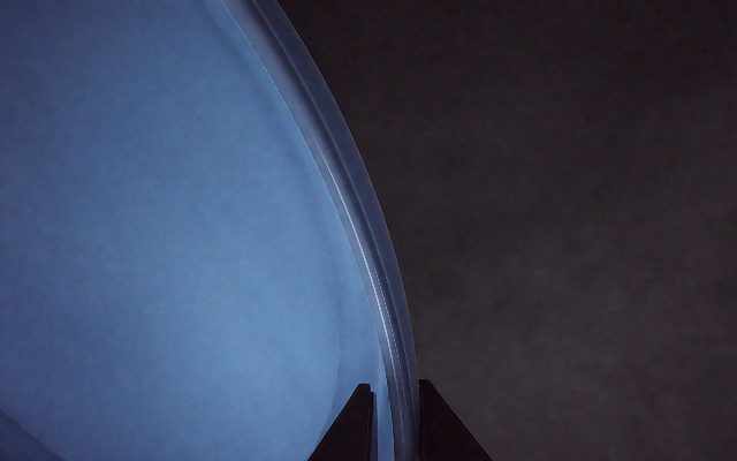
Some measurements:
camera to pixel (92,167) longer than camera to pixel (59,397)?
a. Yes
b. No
b
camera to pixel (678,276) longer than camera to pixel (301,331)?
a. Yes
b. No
a
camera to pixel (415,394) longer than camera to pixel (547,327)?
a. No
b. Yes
a
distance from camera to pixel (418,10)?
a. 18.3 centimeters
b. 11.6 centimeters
a
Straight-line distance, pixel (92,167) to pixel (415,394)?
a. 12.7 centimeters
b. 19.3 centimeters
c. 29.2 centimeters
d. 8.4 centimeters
d
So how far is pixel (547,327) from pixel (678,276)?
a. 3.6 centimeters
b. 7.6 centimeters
a
